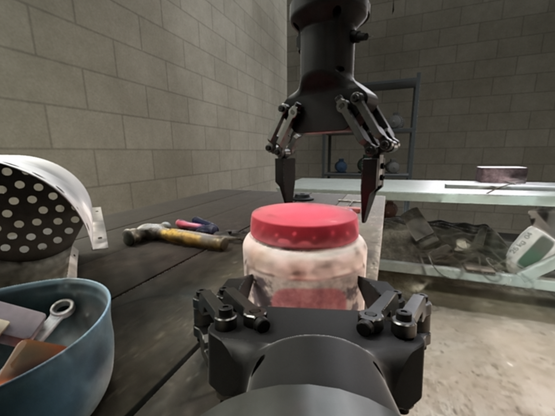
distance between the grey perforated metal cover @ (x=43, y=266) and the yellow handled hammer @ (x=143, y=230) - 0.16 m
nearest pick (the grey perforated metal cover @ (x=43, y=266), the silver combination wrench @ (x=54, y=321)) - the silver combination wrench
depth at the yellow handled hammer @ (x=143, y=230) - 0.55 m
the silver combination wrench @ (x=54, y=321) to the surface at (x=33, y=198) straight line - 1.37 m
measured distance the surface at (x=88, y=253) to the surface at (x=104, y=195) - 1.23 m
estimated 3D distance, the surface at (x=9, y=163) to the surface at (x=455, y=196) - 1.95 m
farther from camera (the surface at (x=145, y=123) vs the surface at (x=33, y=198)) - the surface at (x=145, y=123)
